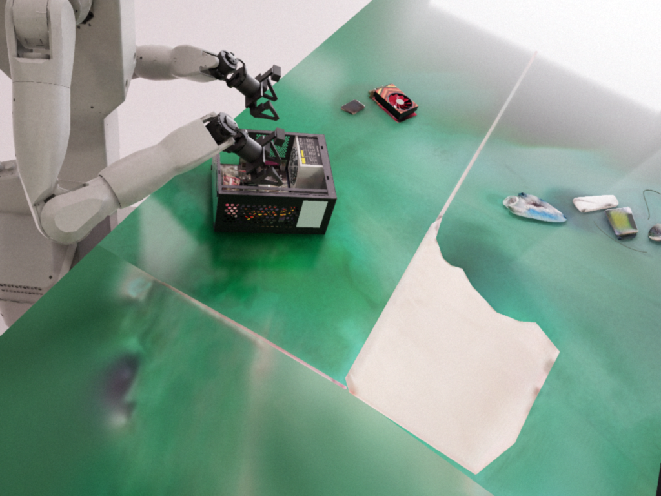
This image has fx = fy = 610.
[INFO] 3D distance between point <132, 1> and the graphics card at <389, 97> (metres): 1.09
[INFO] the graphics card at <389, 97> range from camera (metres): 2.37
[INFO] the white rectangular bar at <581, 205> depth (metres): 2.25
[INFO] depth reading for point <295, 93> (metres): 2.31
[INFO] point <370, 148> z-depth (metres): 2.21
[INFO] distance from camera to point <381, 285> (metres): 1.85
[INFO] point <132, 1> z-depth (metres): 1.57
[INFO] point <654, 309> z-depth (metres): 2.04
